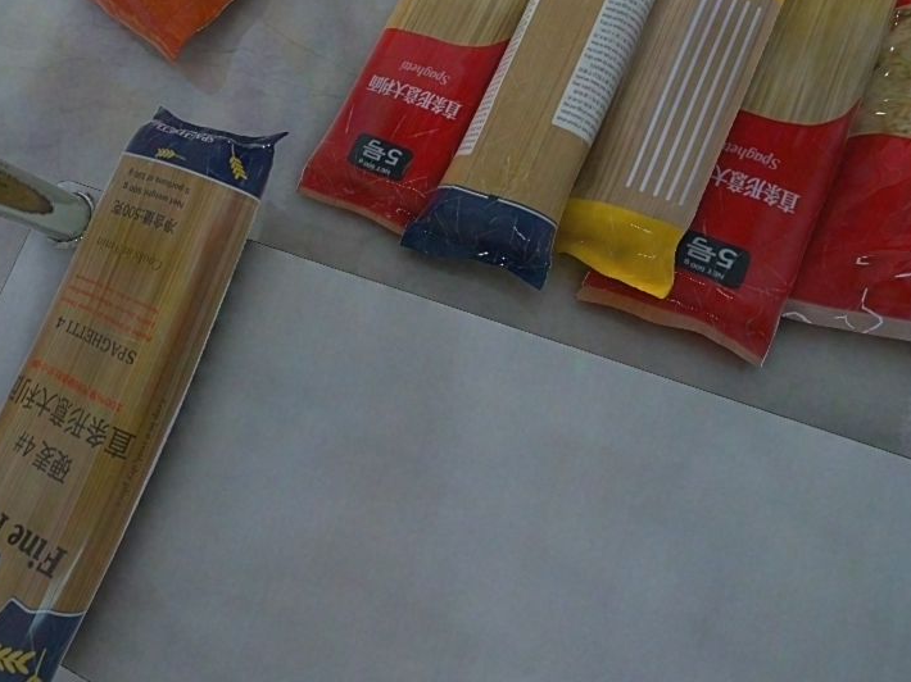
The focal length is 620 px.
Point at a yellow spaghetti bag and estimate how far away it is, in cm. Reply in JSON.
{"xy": [690, 33], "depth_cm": 28.9}
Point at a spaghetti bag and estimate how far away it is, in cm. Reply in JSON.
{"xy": [144, 357], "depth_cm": 25.9}
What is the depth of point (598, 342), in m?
0.317
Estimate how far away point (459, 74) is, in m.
0.339
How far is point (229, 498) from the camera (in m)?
0.268
